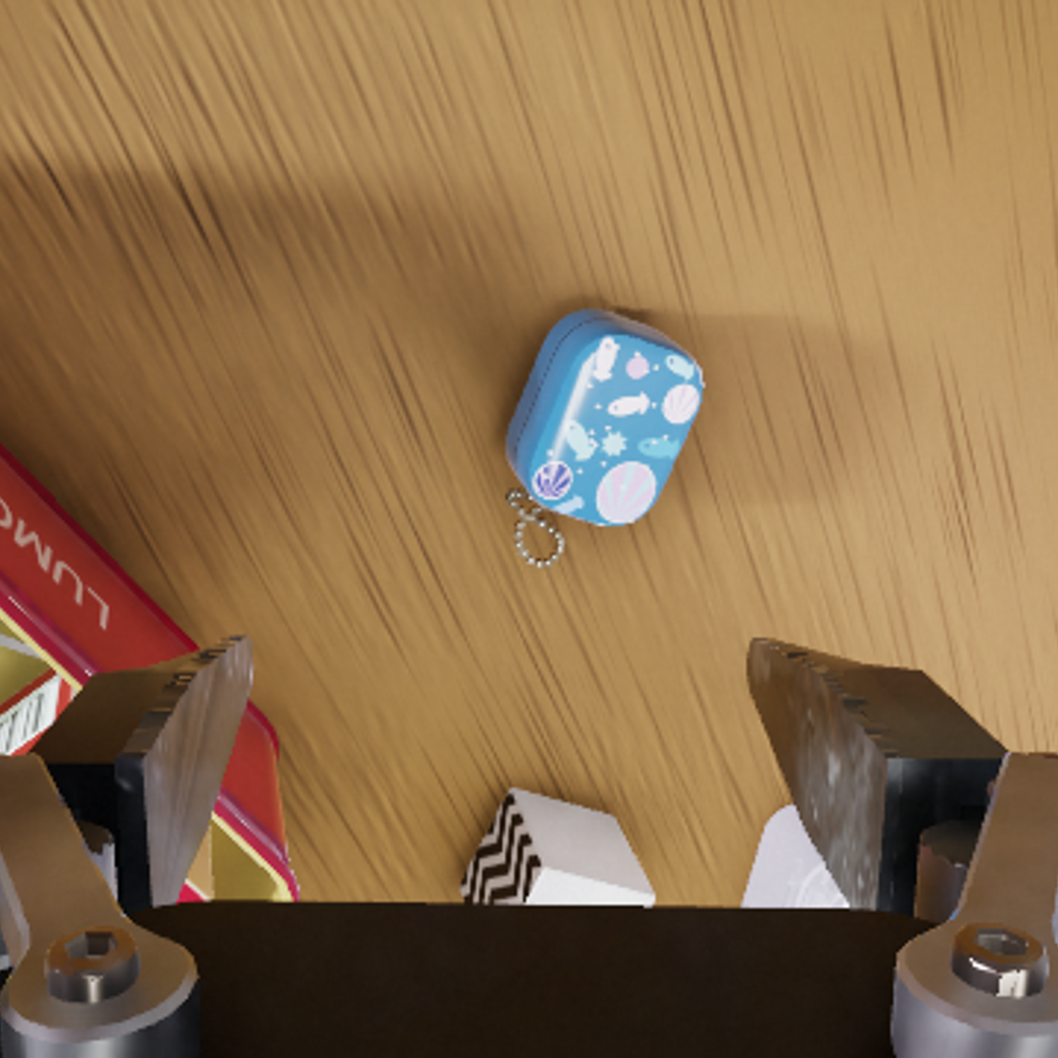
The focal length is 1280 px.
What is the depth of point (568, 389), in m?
0.25
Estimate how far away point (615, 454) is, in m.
0.26
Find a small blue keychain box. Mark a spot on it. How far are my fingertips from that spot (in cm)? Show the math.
Where the fingertips would meet: pixel (499, 651), depth ≈ 18.6 cm
Small blue keychain box: pixel (598, 448), depth ≈ 25.5 cm
Ahead = object depth - fingertip depth = 25.5 - 18.6 = 6.9 cm
Right of the fingertips ≈ 2.2 cm
Down from the fingertips ≈ -3.4 cm
Total distance = √(ahead² + right² + down²) = √(6.9² + 2.2² + (-3.4)²) = 8.0 cm
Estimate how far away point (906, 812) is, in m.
0.12
